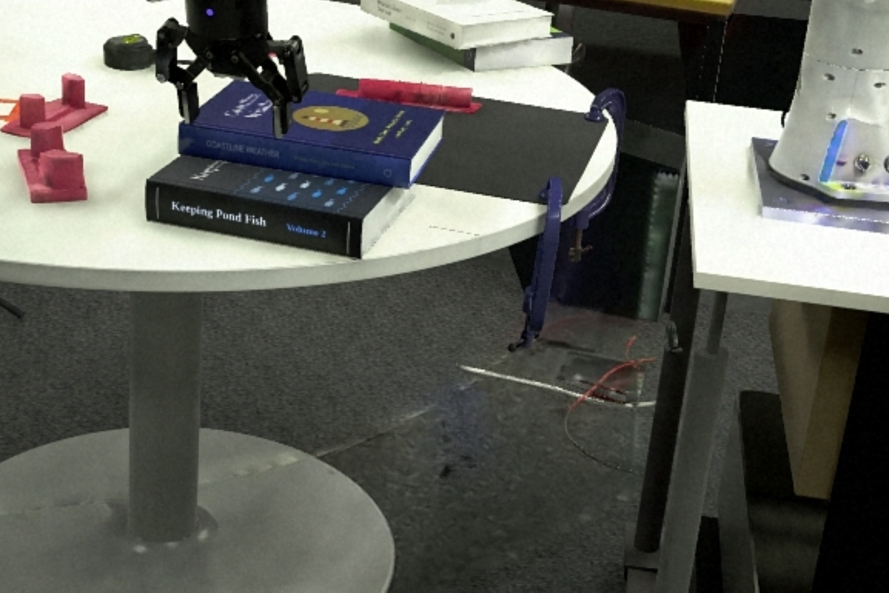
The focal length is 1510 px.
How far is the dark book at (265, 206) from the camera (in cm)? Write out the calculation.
Real size ≈ 26.1 cm
Endpoints: (144, 189), (391, 224)
Apparent size = √((391 - 144)² + (224 - 189)²) = 249 px
Depth = focal length · real size / apparent size = 1510 · 26.1 / 249 = 158.3 cm
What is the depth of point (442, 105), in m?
2.03
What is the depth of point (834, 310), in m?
1.60
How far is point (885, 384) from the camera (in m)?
1.61
